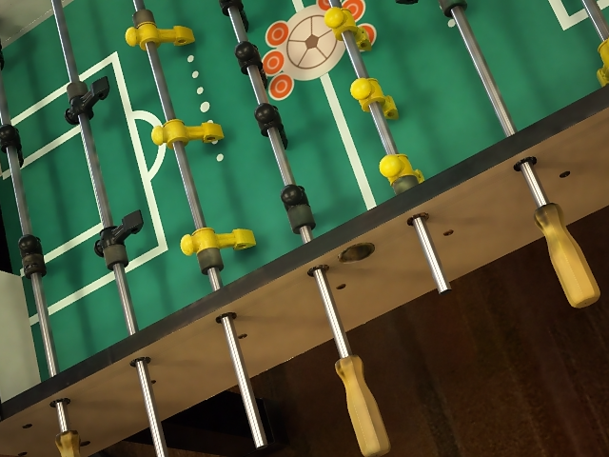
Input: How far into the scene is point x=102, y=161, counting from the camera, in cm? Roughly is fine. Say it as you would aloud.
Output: one hundred sixty-five centimetres
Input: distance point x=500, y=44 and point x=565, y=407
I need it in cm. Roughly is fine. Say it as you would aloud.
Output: eighty-five centimetres
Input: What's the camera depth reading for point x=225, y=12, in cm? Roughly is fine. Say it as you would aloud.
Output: one hundred forty-nine centimetres
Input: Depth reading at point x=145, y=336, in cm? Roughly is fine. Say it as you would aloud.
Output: one hundred thirty-seven centimetres
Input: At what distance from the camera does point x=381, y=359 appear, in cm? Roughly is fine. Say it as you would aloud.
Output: two hundred twelve centimetres
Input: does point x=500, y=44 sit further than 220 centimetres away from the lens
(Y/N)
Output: N
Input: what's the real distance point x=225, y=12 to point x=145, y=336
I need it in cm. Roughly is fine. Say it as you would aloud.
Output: forty-nine centimetres
